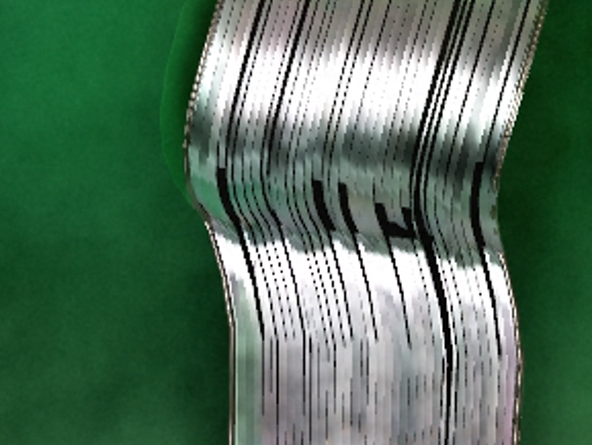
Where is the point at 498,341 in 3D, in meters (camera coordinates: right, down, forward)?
(0.028, 0.017, 0.201)

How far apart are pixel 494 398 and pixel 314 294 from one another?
29 millimetres

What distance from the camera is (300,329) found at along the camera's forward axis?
0.665 ft

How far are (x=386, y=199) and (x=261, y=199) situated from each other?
1.7cm

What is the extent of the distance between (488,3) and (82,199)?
0.078 metres

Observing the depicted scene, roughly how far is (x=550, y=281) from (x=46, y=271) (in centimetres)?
7.8

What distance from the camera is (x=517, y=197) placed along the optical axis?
0.221 meters

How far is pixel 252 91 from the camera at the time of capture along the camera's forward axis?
0.185 meters

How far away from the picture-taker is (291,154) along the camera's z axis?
0.614 ft

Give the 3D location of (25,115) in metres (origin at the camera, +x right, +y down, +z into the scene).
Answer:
(-0.042, -0.016, 0.230)

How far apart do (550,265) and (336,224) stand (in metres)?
0.041

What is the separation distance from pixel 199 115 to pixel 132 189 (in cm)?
4.3

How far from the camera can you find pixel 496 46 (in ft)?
0.591

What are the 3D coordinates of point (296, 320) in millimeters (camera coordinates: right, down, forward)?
(0, 14, 203)

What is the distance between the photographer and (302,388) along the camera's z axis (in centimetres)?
20.3

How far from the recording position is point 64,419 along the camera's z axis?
22.8 cm

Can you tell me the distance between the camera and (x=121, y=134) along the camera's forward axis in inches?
8.98

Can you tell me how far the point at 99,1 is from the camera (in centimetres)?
22.9
